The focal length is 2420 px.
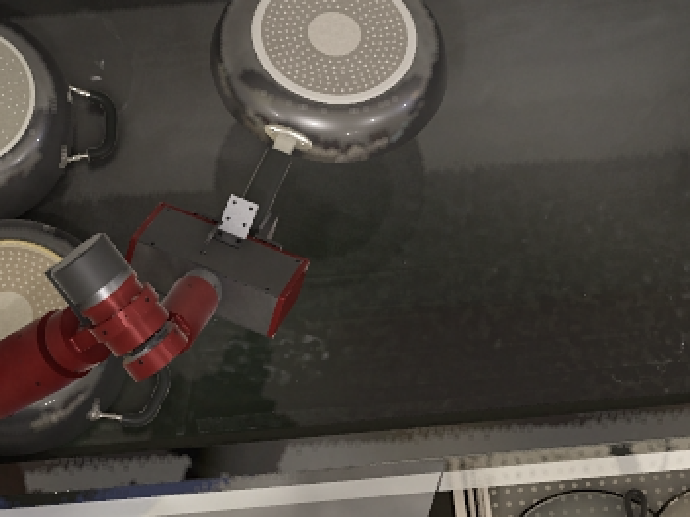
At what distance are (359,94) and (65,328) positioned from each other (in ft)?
1.39

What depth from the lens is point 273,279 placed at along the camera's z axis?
2175 millimetres

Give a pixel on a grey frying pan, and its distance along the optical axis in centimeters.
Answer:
(361, 91), 233.4 centimeters

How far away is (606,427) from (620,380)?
0.196 ft

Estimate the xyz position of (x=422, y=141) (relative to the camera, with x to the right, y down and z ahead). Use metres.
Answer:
(0.082, -0.123, 2.556)

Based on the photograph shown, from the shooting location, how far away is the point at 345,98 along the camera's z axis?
2327 millimetres

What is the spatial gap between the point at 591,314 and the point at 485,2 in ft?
1.21

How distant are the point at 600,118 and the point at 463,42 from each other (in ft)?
0.55

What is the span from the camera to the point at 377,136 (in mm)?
2335

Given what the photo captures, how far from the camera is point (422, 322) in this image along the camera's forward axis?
8.157 feet

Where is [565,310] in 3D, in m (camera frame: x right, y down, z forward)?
(0.227, 0.053, 2.497)

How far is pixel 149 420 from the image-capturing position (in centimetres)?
242.4

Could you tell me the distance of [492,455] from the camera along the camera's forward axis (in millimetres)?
2427

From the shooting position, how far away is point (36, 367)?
6.838 feet

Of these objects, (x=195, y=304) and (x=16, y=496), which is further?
(x=16, y=496)

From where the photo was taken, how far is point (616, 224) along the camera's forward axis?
2532mm

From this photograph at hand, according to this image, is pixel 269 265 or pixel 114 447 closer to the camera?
pixel 269 265
